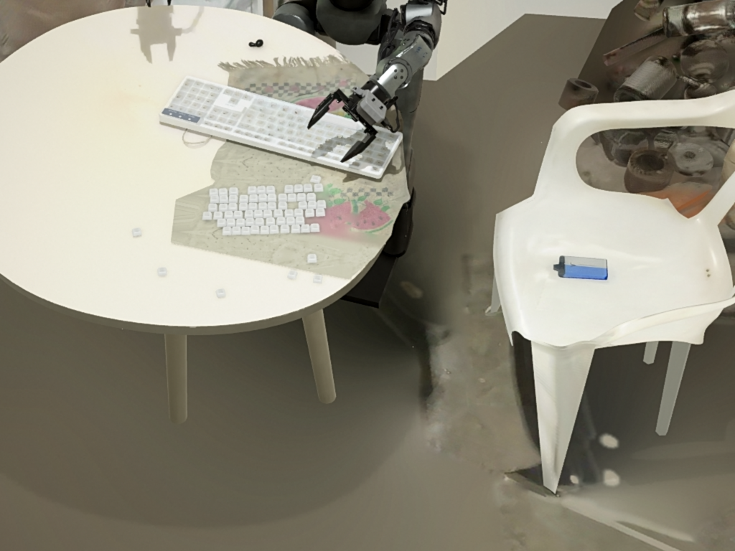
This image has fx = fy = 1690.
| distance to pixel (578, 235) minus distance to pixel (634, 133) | -2.2 feet |
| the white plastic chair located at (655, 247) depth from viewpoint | 11.5 feet |
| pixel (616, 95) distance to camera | 13.4 feet |
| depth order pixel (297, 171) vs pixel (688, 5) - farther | Pixel (688, 5) |
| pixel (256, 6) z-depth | 13.5 feet |
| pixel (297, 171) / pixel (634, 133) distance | 4.2 feet |
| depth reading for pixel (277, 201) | 10.1 feet |
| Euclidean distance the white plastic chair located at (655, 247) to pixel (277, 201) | 2.9 feet |
